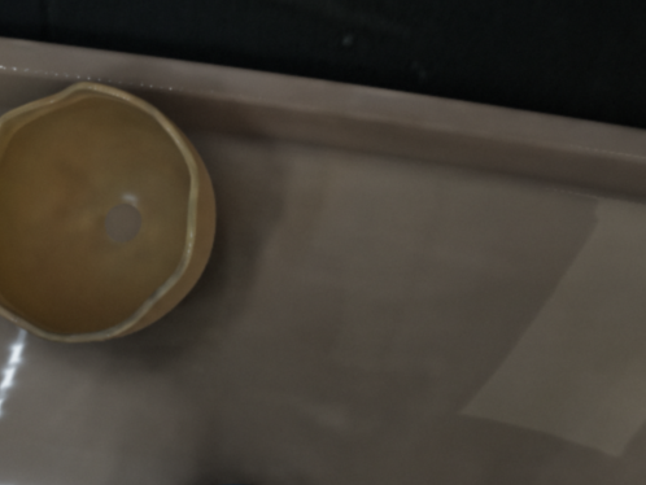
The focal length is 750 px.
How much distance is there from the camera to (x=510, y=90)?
0.517 ft

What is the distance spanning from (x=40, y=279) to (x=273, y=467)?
0.06 metres

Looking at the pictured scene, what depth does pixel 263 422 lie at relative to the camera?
0.15 meters

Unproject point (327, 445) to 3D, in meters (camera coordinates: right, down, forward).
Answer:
(0.001, 0.041, 0.150)

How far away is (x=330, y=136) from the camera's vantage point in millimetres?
148

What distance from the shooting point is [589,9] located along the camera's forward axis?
15.9cm

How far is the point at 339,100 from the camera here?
14.2 cm

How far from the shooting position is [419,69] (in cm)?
15.6

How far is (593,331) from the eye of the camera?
15.6 cm

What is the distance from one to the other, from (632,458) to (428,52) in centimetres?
9.3

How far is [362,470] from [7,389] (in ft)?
0.24

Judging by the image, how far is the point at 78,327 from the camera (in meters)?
0.13

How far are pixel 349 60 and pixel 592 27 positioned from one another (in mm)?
51

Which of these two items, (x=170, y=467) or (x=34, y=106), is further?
(x=170, y=467)

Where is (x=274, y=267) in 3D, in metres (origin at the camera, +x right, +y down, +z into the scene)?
(-0.010, 0.005, 0.151)

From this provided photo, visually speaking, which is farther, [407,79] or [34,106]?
[407,79]

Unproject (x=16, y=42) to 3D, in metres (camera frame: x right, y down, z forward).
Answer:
(-0.058, -0.038, 0.138)

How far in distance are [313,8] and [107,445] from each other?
0.322ft

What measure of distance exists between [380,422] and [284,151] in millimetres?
58

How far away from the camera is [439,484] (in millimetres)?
153
